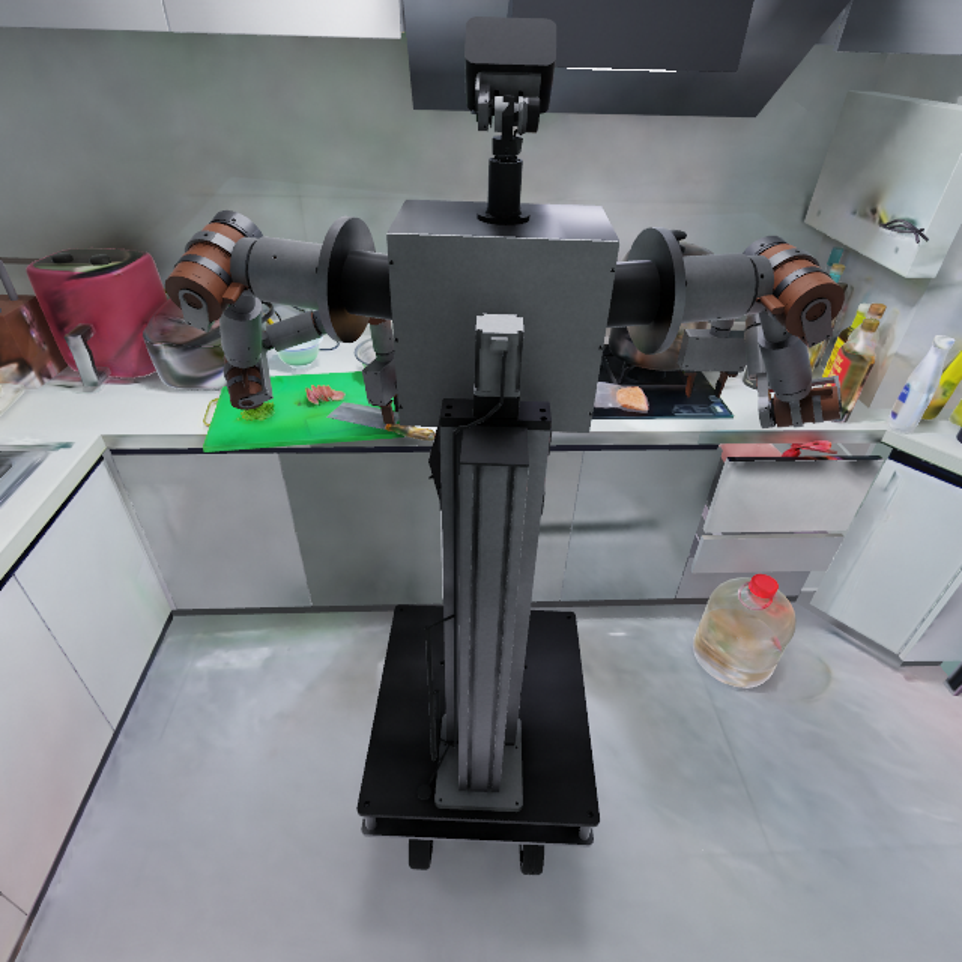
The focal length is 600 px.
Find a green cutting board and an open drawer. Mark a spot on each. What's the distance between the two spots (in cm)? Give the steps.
Green cutting board: pixel (289, 406), depth ≈ 155.3 cm
Open drawer: pixel (770, 481), depth ≈ 159.4 cm
Offset in the image plane ≈ 128.6 cm
Depth offset = 159.4 − 155.3 = 4.1 cm
Total distance = √(offset in the image plane² + depth offset²) = √(128.6² + 4.1²) = 128.7 cm
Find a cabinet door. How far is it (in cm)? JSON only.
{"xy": [245, 547], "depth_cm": 174.0}
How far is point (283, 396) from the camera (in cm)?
159.5
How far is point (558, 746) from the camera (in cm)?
125.9
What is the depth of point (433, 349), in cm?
81.7
